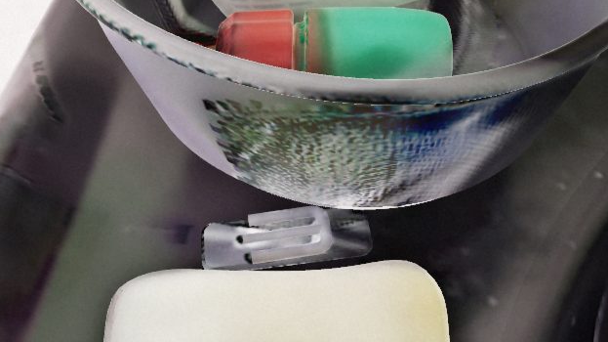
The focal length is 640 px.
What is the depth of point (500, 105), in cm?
12.7
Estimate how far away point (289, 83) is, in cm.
11.3
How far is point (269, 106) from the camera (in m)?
0.123
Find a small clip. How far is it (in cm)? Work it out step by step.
Location: (267, 250)
Edges: (201, 248), (368, 226)
Size in the image = √((368 - 201)² + (248 - 226)²) = 168 px
Physical size ≈ 4.8 cm
Distance from the camera = focal length × physical size / size in the image = 640 × 4.8 / 168 = 18.3 cm
